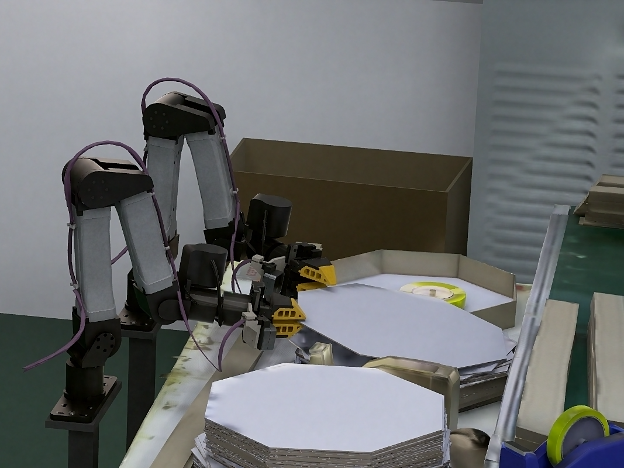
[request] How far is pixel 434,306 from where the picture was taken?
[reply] 15.2 ft
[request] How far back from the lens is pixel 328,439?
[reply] 12.9 ft
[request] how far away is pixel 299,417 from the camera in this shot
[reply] 13.1 ft
